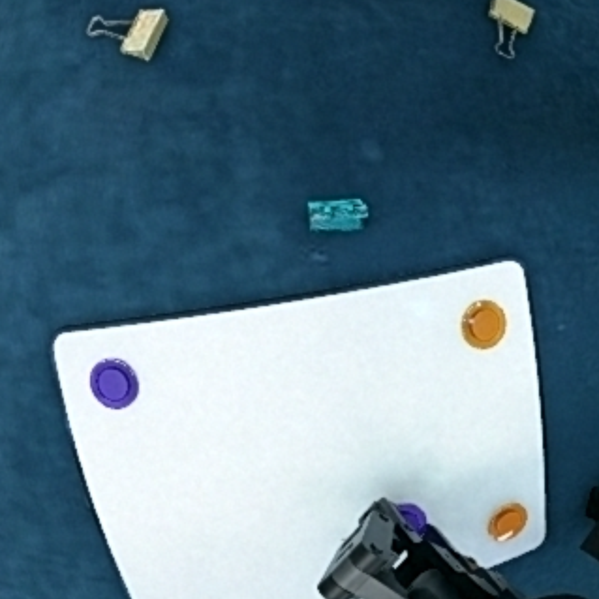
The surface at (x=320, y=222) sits 245 millimeters from the camera.
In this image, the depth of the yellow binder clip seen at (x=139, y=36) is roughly 232 millimeters.
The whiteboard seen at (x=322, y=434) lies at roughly 254 millimeters from the camera.
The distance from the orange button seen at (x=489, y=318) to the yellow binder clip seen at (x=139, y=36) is 279 millimeters.
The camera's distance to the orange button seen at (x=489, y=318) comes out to 252 millimeters.
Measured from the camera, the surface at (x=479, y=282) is 257 millimeters away.
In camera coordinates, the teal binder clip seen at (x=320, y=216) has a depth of 238 millimeters.
